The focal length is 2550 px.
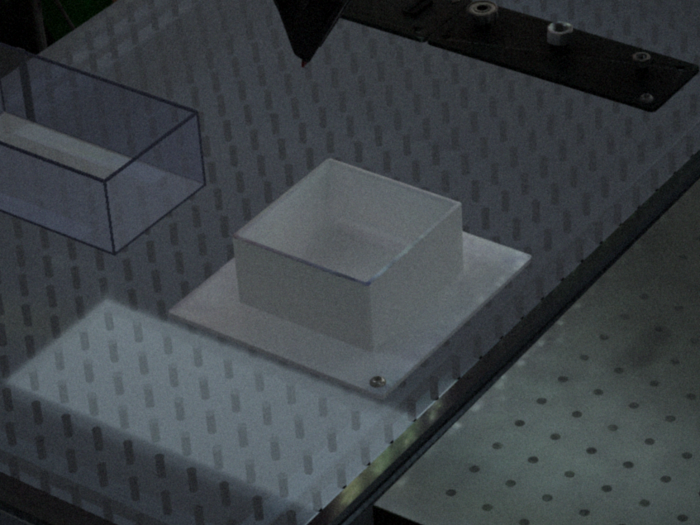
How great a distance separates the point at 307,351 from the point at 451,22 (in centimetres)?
42.1

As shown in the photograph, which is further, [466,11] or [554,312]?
[466,11]

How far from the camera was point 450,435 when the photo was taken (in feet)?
5.009

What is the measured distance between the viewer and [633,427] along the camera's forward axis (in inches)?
59.95

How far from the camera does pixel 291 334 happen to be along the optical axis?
64.40 inches

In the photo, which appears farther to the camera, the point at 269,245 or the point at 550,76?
the point at 550,76

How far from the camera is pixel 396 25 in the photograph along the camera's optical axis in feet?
6.402

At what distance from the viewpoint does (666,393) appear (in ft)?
5.079

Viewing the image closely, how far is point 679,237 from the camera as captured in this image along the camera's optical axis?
168.1cm

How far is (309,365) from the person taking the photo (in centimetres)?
160.8

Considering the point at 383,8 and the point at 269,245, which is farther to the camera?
the point at 383,8

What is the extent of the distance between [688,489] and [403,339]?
9.25 inches

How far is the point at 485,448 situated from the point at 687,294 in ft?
0.650

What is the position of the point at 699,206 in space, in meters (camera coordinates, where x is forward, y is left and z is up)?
(1.710, -0.234, 0.038)

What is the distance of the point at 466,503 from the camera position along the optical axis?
1475mm

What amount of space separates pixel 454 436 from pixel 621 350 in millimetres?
131

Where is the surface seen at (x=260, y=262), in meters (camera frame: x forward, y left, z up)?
(1.634, 0.057, 0.000)
